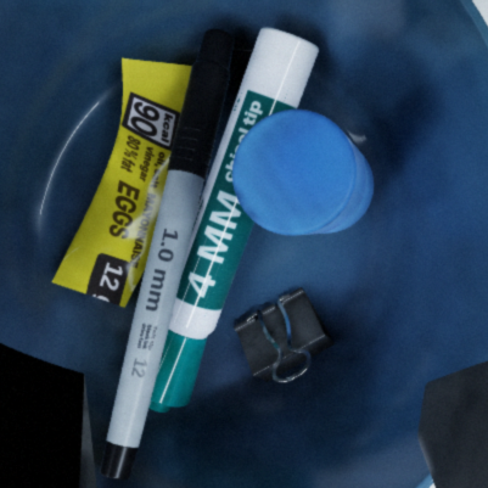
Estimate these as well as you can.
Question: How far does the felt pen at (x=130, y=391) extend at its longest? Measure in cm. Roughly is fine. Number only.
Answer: 9

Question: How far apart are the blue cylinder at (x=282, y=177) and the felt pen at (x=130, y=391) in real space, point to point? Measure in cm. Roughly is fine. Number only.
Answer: 8

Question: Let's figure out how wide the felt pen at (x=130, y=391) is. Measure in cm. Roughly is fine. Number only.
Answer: 1

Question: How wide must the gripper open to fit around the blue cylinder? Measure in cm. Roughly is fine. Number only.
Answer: 3

